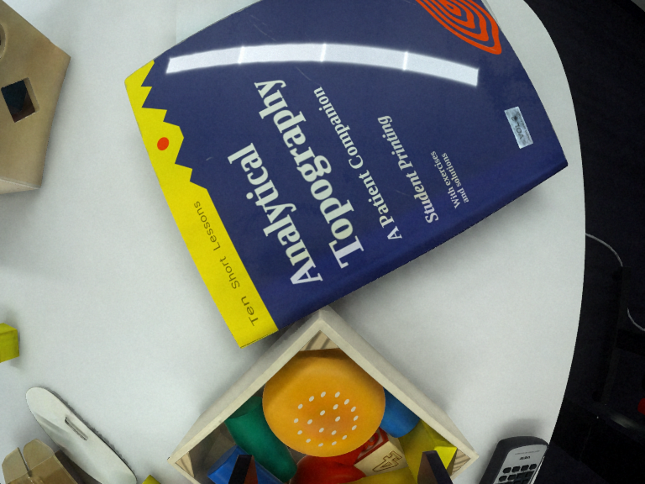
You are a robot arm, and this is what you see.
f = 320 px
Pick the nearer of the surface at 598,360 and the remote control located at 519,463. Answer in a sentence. The remote control located at 519,463 is nearer the lens.
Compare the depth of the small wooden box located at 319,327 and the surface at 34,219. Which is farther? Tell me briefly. The surface at 34,219.
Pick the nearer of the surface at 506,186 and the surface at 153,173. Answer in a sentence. The surface at 506,186 is in front.
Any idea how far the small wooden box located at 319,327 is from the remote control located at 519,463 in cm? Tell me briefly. About 22.0 centimetres apart.
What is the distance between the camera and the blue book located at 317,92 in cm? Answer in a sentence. I'd estimate 15.9 centimetres.
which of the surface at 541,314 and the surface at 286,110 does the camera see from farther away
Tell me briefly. The surface at 541,314, by depth.
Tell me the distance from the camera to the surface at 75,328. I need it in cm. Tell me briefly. Somewhere near 20.2 centimetres.
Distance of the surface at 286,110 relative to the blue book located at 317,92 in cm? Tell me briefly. Looks like 1.9 centimetres.
